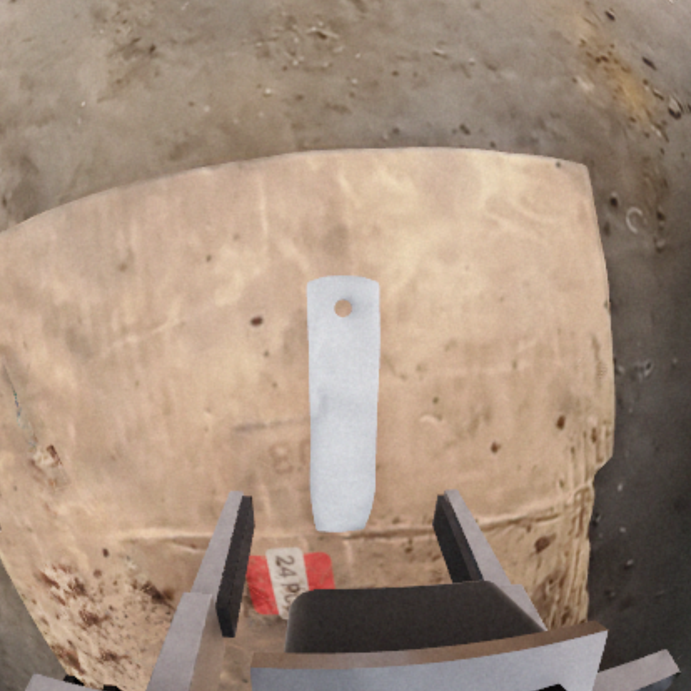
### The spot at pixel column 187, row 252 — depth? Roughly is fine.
19 cm

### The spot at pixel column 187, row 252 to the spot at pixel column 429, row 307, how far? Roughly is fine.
12 cm

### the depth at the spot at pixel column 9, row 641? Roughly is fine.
21 cm

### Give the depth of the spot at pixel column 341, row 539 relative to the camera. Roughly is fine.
19 cm

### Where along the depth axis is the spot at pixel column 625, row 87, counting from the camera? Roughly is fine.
22 cm

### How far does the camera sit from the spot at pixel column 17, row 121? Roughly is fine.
22 cm

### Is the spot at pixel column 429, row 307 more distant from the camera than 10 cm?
yes

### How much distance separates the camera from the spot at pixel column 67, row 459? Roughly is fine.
19 cm

